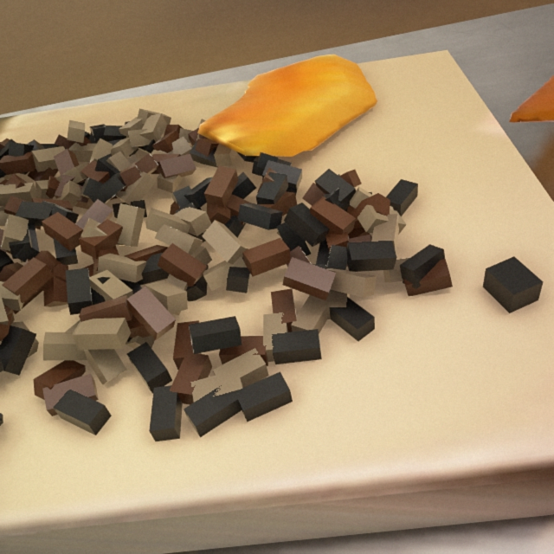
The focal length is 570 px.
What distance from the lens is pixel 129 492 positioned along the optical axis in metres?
0.129

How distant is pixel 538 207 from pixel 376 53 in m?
0.168

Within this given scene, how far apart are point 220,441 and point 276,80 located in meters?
0.157

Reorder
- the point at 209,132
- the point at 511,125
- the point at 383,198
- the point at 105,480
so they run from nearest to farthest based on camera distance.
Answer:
the point at 105,480
the point at 383,198
the point at 209,132
the point at 511,125

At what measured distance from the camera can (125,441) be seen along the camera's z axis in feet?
0.453

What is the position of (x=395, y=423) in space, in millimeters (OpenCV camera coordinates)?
(27, 34, 131)

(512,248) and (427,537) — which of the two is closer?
(427,537)

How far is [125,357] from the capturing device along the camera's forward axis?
0.514 feet

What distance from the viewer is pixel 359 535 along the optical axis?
13.5 cm

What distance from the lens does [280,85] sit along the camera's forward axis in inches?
9.16

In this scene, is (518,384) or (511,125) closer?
(518,384)

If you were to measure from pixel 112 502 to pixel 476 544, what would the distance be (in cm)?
8.2

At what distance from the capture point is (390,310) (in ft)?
0.508

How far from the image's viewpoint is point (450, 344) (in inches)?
5.69

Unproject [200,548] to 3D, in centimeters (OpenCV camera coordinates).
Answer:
(-1.8, 6.4, 13.6)

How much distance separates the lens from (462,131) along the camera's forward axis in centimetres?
20.9

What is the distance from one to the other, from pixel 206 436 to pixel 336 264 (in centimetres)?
5.5
